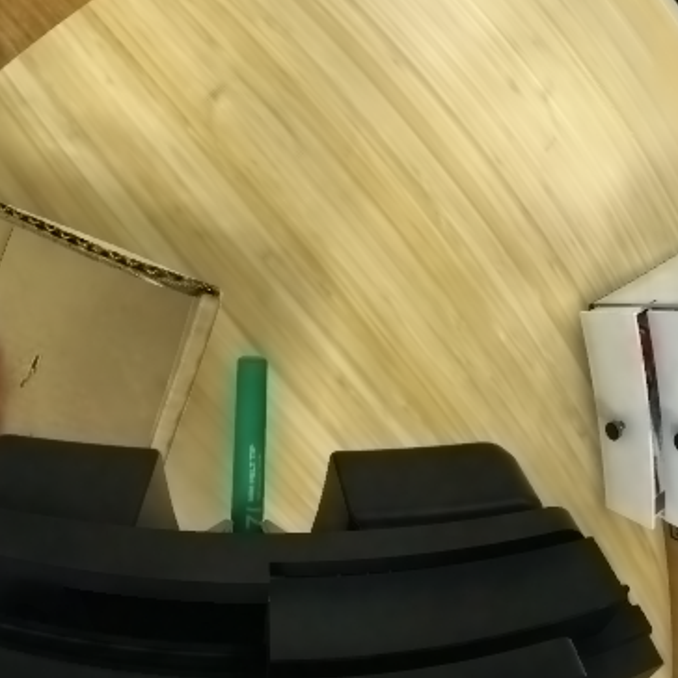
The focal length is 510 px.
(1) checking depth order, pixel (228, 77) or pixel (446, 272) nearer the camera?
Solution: pixel (228, 77)
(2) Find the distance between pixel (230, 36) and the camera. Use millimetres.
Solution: 255 mm
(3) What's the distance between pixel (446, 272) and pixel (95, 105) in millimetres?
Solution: 228 mm
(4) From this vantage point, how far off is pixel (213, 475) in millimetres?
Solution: 278 mm
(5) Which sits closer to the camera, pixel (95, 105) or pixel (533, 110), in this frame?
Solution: pixel (95, 105)
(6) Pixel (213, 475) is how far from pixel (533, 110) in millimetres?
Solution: 312 mm
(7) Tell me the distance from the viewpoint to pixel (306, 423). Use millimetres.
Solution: 289 mm
